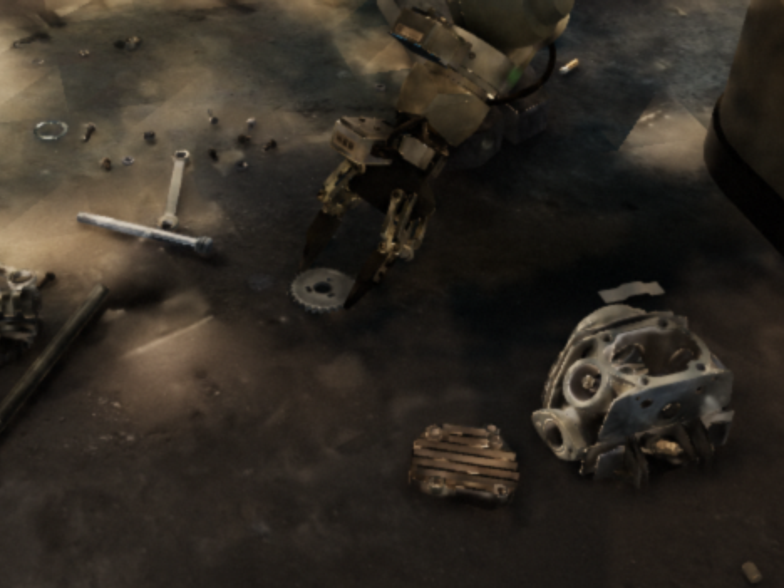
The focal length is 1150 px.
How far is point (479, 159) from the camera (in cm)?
128.6
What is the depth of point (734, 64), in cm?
114.0
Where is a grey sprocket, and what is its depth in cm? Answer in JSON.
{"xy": [340, 294], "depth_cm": 102.5}
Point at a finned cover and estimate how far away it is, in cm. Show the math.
Pixel: (481, 473)
Edge pixels: (410, 466), (517, 466)
Apparent size = 517 − 410 = 107 px
Real size ≈ 8.6 cm
Depth = focal length × real size ÷ apparent size = 1150 × 8.6 ÷ 107 = 92.4 cm
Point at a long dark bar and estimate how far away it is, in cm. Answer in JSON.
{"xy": [34, 377], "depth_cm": 102.5}
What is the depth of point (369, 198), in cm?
100.9
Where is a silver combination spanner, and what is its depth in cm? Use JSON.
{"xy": [170, 208], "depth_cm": 123.1}
